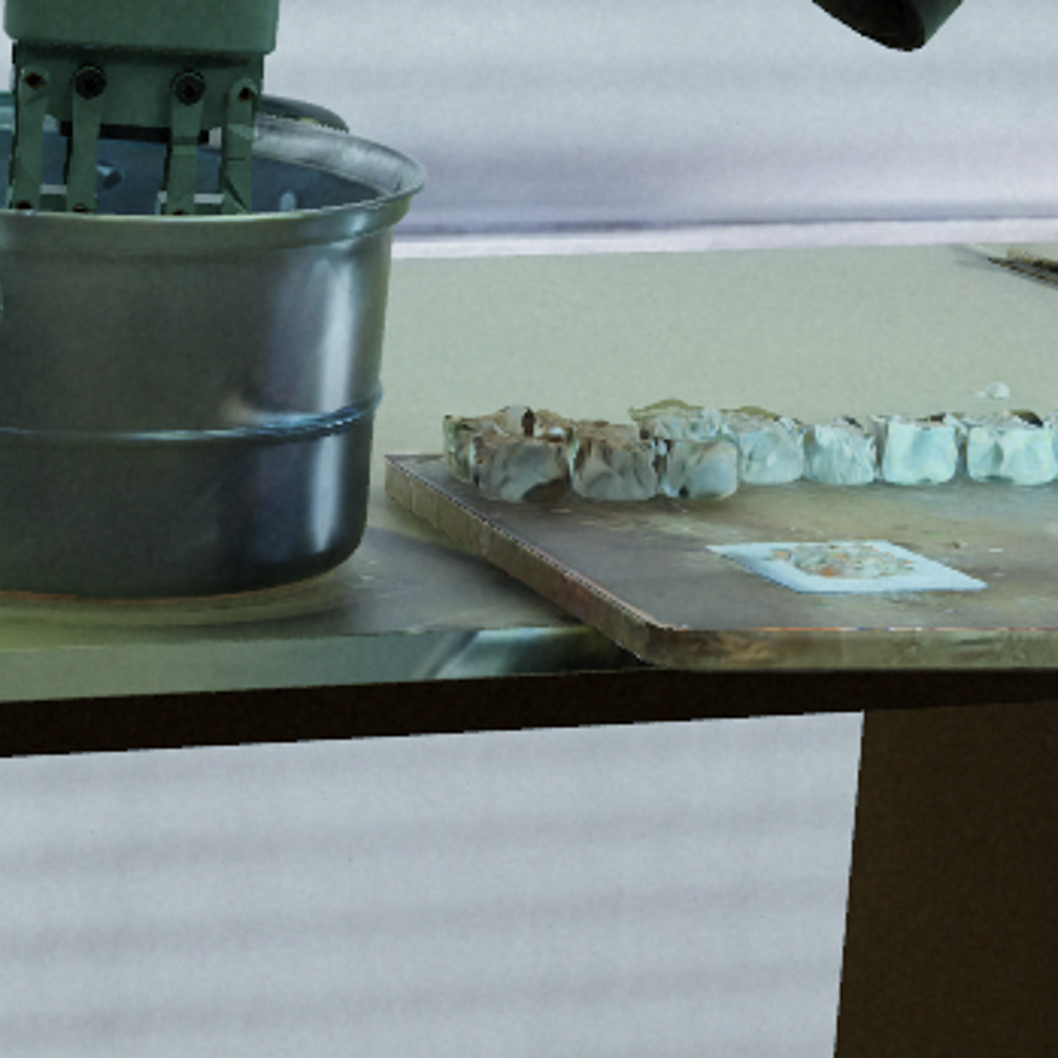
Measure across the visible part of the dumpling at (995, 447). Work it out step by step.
True size ≈ 3.5 cm
Edges: (958, 450), (1051, 445)
Size in pixels = √((1051 − 958)² + (450 − 445)²) = 93 px
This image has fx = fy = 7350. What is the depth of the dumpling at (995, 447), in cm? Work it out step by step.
Depth = focal length × true size ÷ size in pixels = 7350 × 3.5 ÷ 93 = 276.6 cm
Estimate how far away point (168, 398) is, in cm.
249.9
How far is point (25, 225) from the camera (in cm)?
247.0
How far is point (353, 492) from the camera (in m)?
2.579
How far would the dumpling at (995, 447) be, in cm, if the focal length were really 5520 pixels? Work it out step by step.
Depth = focal length × true size ÷ size in pixels = 5520 × 3.5 ÷ 93 = 207.7 cm
